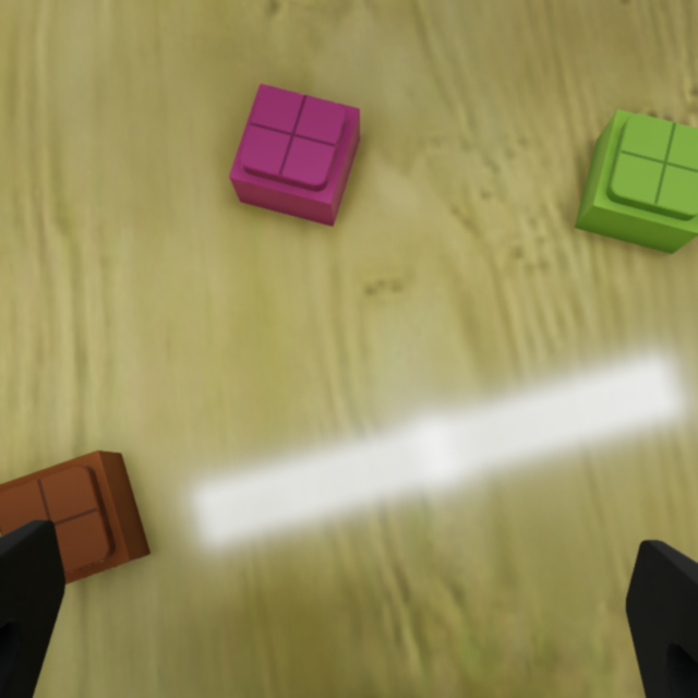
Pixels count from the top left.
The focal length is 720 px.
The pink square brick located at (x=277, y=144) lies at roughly 21 cm from the camera.
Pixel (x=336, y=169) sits 22 cm from the camera.
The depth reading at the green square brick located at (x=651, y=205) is 21 cm.
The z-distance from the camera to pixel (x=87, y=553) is 19 cm.
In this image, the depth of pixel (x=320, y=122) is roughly 21 cm.
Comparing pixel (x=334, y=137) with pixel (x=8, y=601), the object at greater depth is pixel (x=334, y=137).
